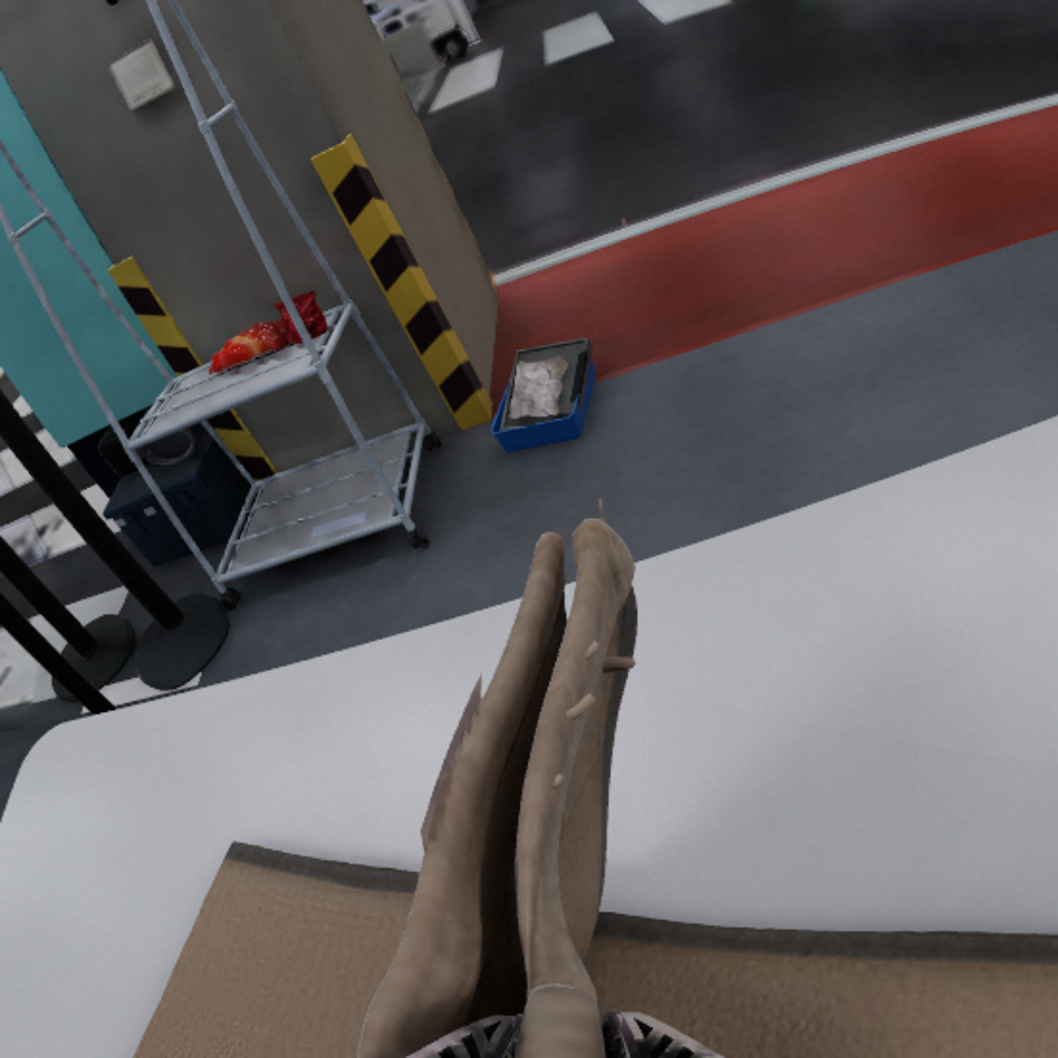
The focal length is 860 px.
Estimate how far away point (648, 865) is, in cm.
30.6
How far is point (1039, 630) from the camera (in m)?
0.317
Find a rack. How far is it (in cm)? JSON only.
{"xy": [321, 521], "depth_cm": 197.1}
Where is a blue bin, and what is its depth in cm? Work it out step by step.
Pixel: (544, 419)
Endpoints: (499, 403), (593, 386)
Span in the image = sqrt((593 - 499)^2 + (403 - 386)^2) = 96 px
True span ≈ 23.6 cm
Distance from the camera = focal length * true span / span in the image = 860 * 23.6 / 96 = 211.4 cm
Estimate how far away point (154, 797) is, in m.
0.421
